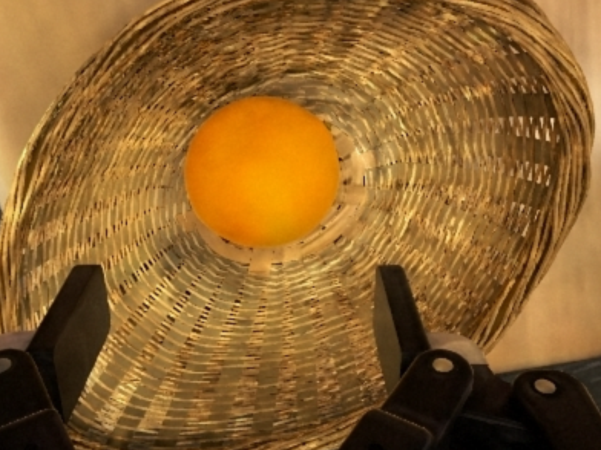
The z-distance from the camera to the orange fruit at <266, 198> is 8 inches.
Along the camera's viewing axis, the point at <341, 239> is 11 inches out.
A straight line from the point at <341, 239> to the brown basket at <574, 121> would be 5 inches long.
Measured from the camera, the farther of the brown basket at <574, 121> and the point at <520, 303> is the point at <520, 303>.
The scene depth at the point at <278, 260> is 12 inches.
Straight-line distance, the point at <413, 43> to the orange fruit at <266, 198>: 3 inches.
The point at <413, 43> sits 8 inches from the camera.
